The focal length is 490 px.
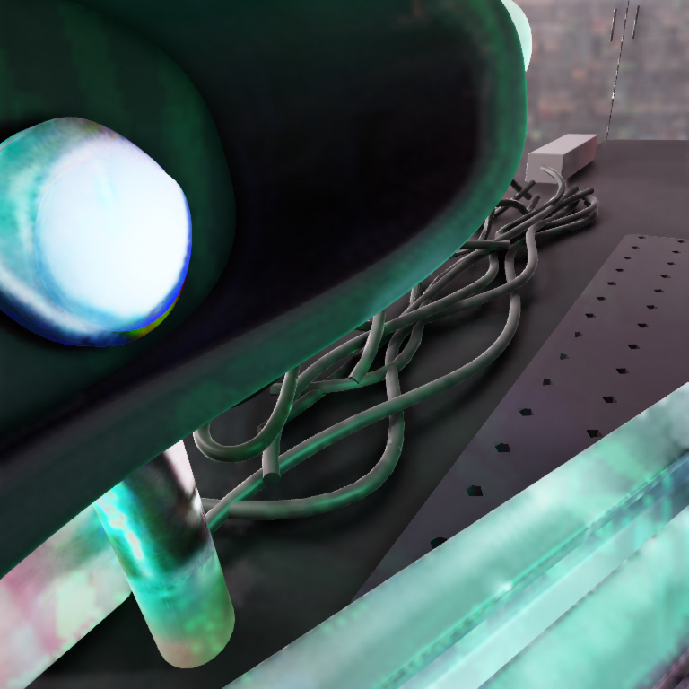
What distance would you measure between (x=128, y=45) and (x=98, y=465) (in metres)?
0.099

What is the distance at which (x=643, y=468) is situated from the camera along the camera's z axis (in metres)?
0.118

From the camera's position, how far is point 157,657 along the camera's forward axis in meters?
0.138

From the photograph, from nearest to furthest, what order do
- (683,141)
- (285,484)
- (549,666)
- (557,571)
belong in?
(549,666) < (557,571) < (285,484) < (683,141)

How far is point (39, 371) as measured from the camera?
0.104 m

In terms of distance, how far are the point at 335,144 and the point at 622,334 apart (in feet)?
0.628

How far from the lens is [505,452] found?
181mm

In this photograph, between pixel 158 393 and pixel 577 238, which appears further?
pixel 577 238

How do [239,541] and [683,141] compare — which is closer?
[239,541]

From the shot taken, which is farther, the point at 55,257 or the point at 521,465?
the point at 521,465

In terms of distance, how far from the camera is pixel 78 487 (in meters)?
0.083

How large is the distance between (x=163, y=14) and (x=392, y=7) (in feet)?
0.179

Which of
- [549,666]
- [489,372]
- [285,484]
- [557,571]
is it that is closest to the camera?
[549,666]

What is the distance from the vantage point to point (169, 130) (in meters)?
0.130

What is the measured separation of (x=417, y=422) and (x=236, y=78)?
15.1 cm

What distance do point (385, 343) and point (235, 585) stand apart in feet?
0.514

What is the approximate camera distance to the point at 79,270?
95 mm

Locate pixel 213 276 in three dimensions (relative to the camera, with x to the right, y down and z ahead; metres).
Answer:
(-0.038, -0.020, 0.145)

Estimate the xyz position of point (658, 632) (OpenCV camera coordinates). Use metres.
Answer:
(0.054, 0.050, 0.085)

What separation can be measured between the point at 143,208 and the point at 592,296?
263 millimetres

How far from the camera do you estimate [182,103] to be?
13.4 centimetres

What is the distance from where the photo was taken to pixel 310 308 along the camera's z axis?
4.46 inches

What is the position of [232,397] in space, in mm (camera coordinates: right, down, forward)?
(-24, 12, 107)
